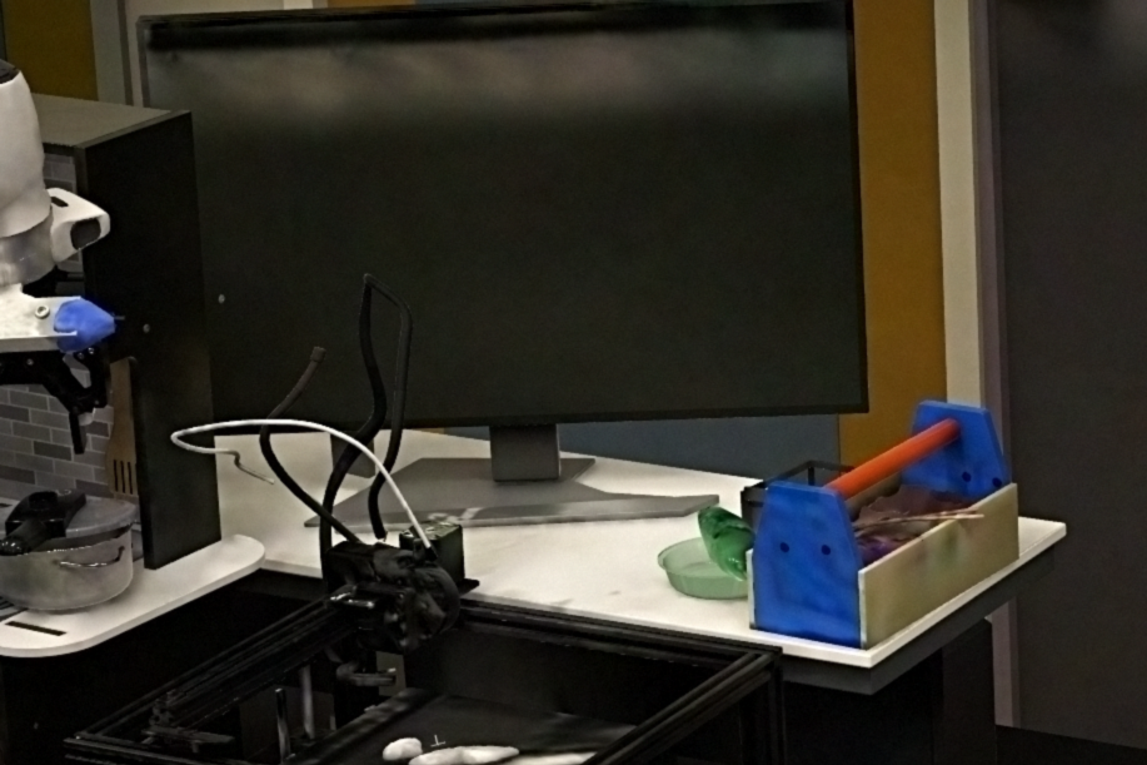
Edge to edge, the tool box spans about 0.13 metres.
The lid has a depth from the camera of 3.91 metres.
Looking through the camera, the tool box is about 3.84 metres away.
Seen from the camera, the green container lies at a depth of 4.06 metres.
